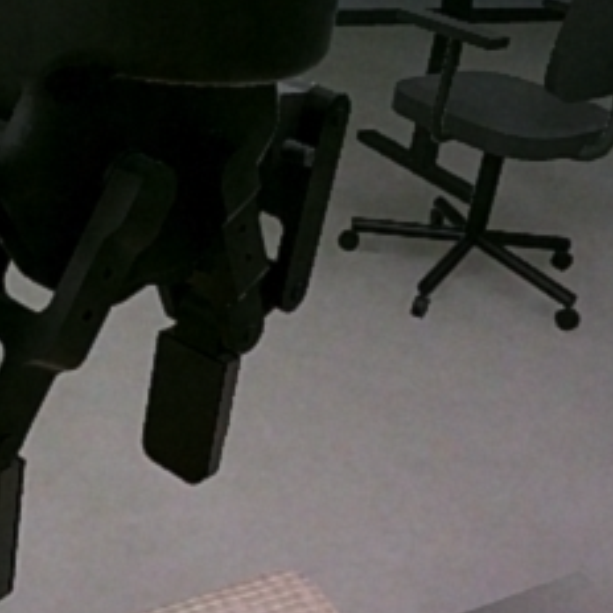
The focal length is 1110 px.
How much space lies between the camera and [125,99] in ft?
0.68

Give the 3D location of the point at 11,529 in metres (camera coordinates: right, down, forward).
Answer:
(-0.062, 0.047, 0.229)

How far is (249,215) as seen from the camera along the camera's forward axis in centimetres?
24.8

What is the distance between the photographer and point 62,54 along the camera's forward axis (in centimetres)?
18.6

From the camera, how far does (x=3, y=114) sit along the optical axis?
0.20 meters

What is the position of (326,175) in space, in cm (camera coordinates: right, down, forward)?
(0.5, -3.3, 28.0)

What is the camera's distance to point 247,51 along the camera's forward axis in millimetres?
192

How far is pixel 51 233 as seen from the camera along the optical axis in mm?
205

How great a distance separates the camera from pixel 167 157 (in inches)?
8.83

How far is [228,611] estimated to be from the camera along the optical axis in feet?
2.18

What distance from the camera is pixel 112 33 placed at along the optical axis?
18.3cm
